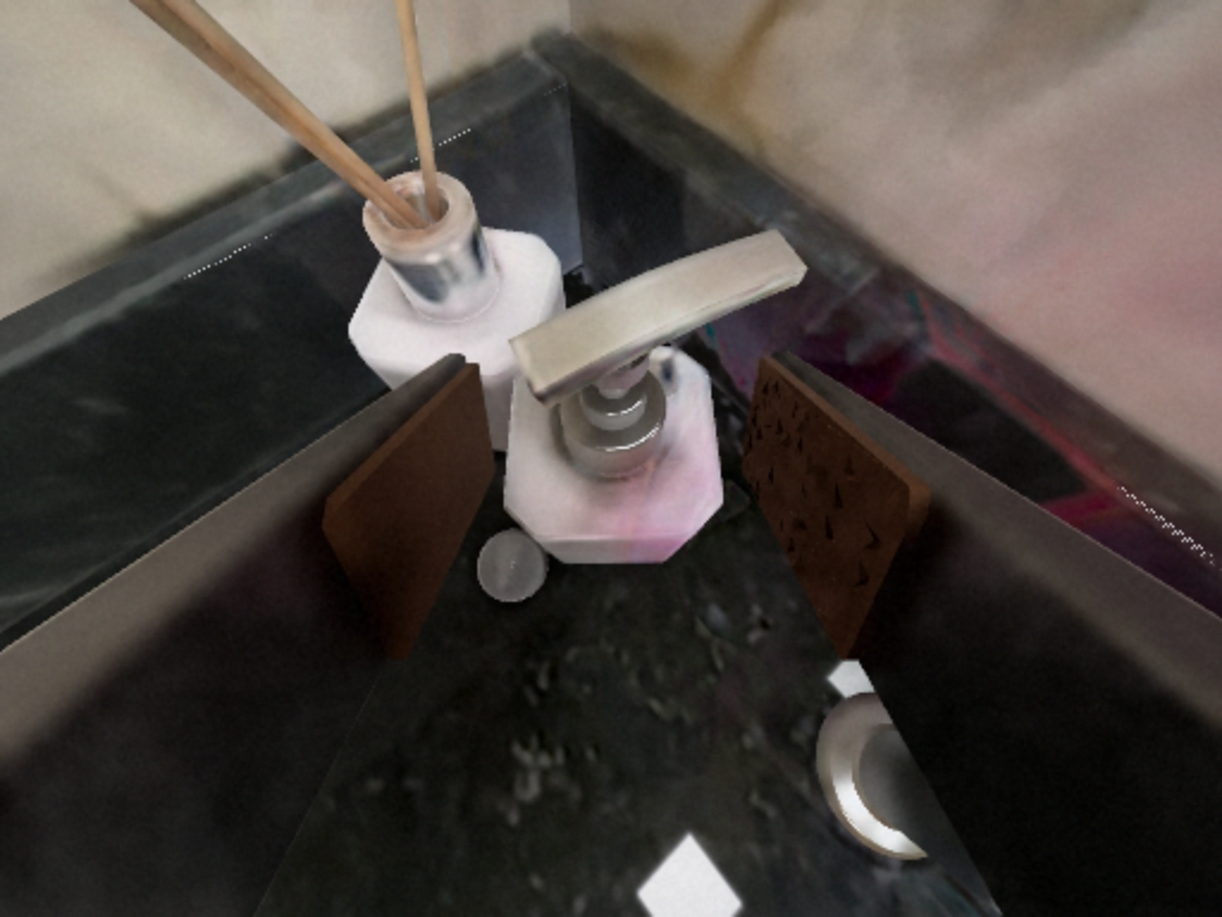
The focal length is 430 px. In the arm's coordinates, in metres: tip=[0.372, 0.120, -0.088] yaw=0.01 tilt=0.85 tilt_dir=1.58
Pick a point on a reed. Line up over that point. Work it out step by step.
Reed: pixel (201, 20)
Where the gripper would land: (616, 436)
Error right in the picture ≈ -0.062 m
Error up in the picture ≈ 0.045 m
Picture right, in the arm's axes = (cos(yaw), sin(yaw)) = (cos(0.01), sin(0.01)) = (1.000, 0.010)
Picture up, in the arm's axes = (-sin(yaw), cos(yaw)) = (-0.010, 1.000)
Move = error right * picture right + error up * picture up = -0.062 * (1.000, 0.010) + 0.045 * (-0.010, 1.000) = (-0.062, 0.044) m
Goal = tip + move = (0.372, 0.120) + (-0.062, 0.044) = (0.310, 0.164) m
Distance to move = sqrt((-0.062)^2 + 0.044^2) = 0.076 m
Already lined up (within 0.02 m)? 0.076 >= 0.02, so no
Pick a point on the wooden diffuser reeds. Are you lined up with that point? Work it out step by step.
Wooden diffuser reeds: pixel (418, 108)
Where the gripper would land: (616, 436)
Error right in the picture ≈ -0.044 m
Error up in the picture ≈ 0.068 m
Picture right, in the arm's axes = (cos(yaw), sin(yaw)) = (cos(0.01), sin(0.01)) = (1.000, 0.010)
Picture up, in the arm's axes = (-sin(yaw), cos(yaw)) = (-0.010, 1.000)
Move = error right * picture right + error up * picture up = -0.044 * (1.000, 0.010) + 0.068 * (-0.010, 1.000) = (-0.045, 0.068) m
Goal = tip + move = (0.372, 0.120) + (-0.045, 0.068) = (0.327, 0.188) m
Distance to move = sqrt((-0.045)^2 + 0.068^2) = 0.082 m
Lined up (within 0.02 m)? 0.082 >= 0.02, so no
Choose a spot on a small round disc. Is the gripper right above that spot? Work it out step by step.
Small round disc: pixel (514, 571)
Where the gripper would land: (616, 436)
Error right in the picture ≈ -0.038 m
Error up in the picture ≈ -0.023 m
Picture right, in the arm's axes = (cos(yaw), sin(yaw)) = (cos(0.01), sin(0.01)) = (1.000, 0.010)
Picture up, in the arm's axes = (-sin(yaw), cos(yaw)) = (-0.010, 1.000)
Move = error right * picture right + error up * picture up = -0.038 * (1.000, 0.010) + (-0.023) * (-0.010, 1.000) = (-0.038, -0.023) m
Goal = tip + move = (0.372, 0.120) + (-0.038, -0.023) = (0.334, 0.097) m
Distance to move = sqrt((-0.038)^2 + (-0.023)^2) = 0.044 m
Lined up (within 0.02 m)? 0.044 >= 0.02, so no
